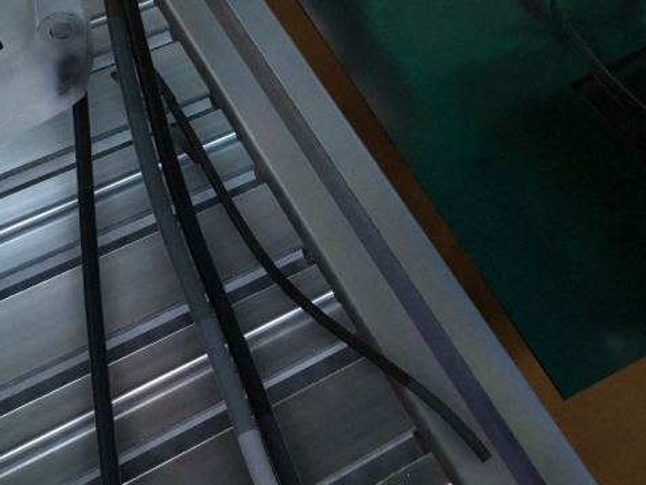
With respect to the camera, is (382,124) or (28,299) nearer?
(28,299)

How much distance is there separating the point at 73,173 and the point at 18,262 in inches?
1.61

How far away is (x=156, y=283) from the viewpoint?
30.7 cm

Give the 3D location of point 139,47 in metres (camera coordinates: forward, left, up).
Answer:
(0.315, 0.068, 0.072)

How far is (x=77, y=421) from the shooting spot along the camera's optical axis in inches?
11.17

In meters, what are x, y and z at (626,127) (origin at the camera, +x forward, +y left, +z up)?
(0.336, -0.123, 0.047)

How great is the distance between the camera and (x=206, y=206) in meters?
0.334

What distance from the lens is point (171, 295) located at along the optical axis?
30.5 centimetres

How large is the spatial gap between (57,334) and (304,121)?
0.128 metres

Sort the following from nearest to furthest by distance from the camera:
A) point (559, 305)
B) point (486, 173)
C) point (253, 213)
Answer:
1. point (253, 213)
2. point (559, 305)
3. point (486, 173)

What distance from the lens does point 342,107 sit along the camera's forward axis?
126.5 cm

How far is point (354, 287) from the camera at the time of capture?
0.311m

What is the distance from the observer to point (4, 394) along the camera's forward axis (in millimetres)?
295

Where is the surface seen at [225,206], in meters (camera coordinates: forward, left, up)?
(0.319, 0.037, 0.013)

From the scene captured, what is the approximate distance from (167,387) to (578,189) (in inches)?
8.12

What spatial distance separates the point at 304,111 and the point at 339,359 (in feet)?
0.345

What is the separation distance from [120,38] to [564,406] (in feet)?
2.903

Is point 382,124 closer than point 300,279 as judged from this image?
No

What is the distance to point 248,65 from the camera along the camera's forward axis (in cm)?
37.2

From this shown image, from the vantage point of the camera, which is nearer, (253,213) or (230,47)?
(253,213)

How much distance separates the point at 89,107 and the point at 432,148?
0.499ft

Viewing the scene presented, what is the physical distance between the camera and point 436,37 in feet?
1.379

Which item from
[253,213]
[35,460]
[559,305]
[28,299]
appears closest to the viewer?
[35,460]
